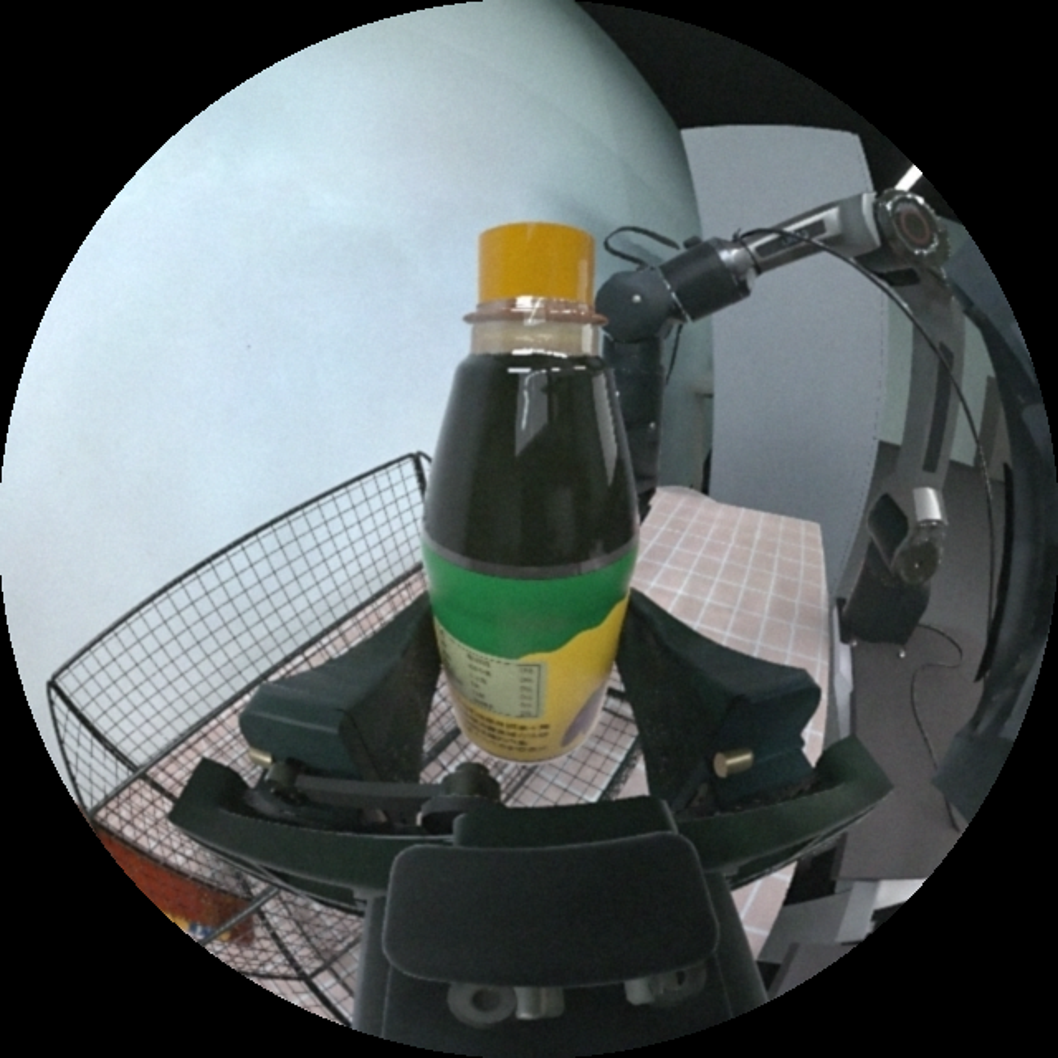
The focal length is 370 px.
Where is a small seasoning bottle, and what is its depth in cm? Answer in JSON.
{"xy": [541, 397], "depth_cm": 6.1}
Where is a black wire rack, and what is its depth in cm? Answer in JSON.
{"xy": [152, 597], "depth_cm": 13.6}
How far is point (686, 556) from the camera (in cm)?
50.4
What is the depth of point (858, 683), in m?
0.233
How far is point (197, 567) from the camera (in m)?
0.162
